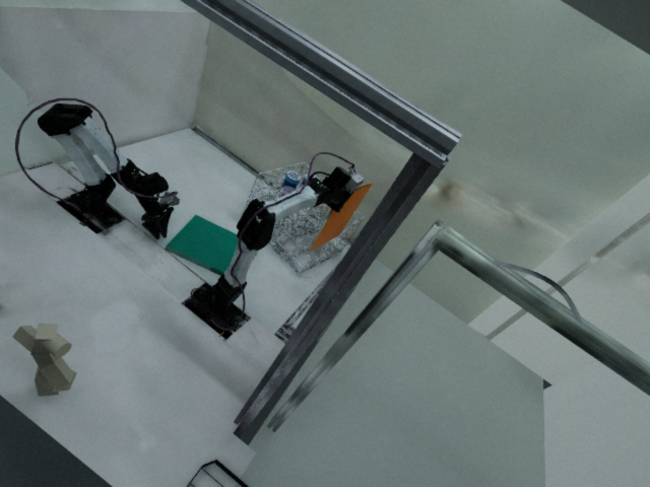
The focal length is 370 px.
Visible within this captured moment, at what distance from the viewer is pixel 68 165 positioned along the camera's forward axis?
1.490 metres

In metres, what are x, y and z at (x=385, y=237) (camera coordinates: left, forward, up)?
(-0.093, 0.564, 0.009)

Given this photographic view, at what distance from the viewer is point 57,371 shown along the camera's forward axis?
0.847 m

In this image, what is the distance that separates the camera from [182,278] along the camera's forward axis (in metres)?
1.343

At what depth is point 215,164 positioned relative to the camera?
1.884 m

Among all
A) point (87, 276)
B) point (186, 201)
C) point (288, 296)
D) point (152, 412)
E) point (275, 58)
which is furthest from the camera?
point (186, 201)

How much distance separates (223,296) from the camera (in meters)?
1.259

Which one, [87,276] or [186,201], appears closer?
[87,276]

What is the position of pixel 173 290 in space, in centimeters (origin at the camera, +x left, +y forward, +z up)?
(53.5, 129.4, -16.6)

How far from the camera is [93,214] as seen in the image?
4.455ft

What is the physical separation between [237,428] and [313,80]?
1043 mm

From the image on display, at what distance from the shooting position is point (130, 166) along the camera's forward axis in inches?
50.36

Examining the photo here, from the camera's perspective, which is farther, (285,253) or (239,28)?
(285,253)

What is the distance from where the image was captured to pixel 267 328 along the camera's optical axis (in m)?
1.346

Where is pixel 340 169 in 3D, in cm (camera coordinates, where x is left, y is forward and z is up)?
(-5.1, 119.8, 24.0)

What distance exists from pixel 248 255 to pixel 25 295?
26.08 inches

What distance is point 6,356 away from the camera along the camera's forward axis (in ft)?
3.168

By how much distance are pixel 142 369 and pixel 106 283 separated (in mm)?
333

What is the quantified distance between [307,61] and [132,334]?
1.017 m

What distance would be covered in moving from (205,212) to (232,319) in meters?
0.556

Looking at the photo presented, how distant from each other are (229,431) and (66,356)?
1.637 feet

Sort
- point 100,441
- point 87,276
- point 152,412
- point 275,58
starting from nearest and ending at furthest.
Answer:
point 275,58 < point 100,441 < point 152,412 < point 87,276

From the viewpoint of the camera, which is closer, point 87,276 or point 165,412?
point 165,412
